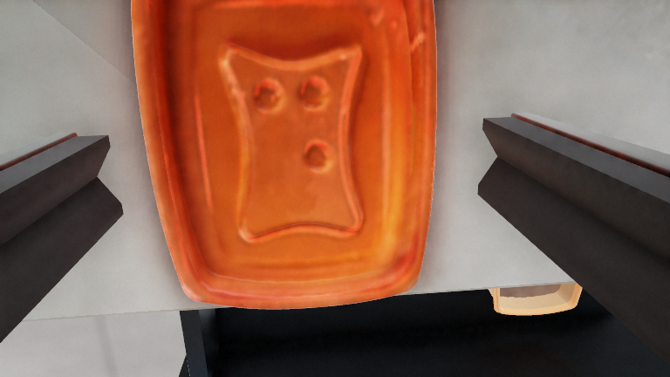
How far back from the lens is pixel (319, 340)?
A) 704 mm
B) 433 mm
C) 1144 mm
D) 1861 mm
B) 433 mm

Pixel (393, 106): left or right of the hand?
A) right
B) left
A) right

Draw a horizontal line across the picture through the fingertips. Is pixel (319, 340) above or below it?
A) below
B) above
A) below

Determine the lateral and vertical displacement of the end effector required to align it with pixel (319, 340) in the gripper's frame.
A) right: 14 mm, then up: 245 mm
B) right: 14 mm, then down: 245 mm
B) right: 14 mm, then down: 245 mm

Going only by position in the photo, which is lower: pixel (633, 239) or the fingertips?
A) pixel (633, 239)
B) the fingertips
A) pixel (633, 239)

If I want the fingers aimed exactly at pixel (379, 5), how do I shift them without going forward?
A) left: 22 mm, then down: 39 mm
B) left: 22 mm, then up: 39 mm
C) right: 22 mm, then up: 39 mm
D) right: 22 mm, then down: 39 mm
C) right: 22 mm, then up: 39 mm

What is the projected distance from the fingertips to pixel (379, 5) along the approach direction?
8 mm

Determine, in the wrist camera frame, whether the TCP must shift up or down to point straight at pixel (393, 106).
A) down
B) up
B) up

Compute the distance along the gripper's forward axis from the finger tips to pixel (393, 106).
8 mm

